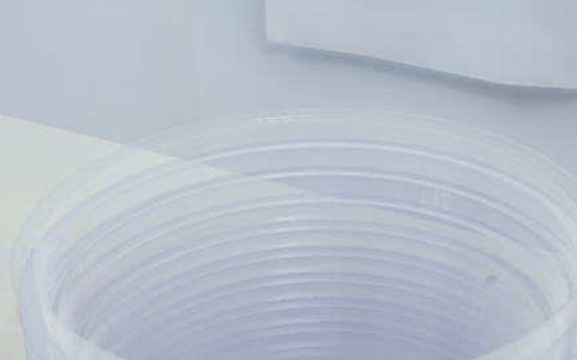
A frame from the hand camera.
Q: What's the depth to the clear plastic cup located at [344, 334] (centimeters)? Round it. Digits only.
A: 21
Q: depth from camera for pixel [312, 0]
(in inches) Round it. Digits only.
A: 56
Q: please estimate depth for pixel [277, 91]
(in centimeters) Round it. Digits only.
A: 152
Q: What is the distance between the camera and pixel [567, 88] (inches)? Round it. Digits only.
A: 49
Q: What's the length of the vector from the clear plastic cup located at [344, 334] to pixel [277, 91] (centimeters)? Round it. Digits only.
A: 132
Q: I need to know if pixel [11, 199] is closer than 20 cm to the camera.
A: No.
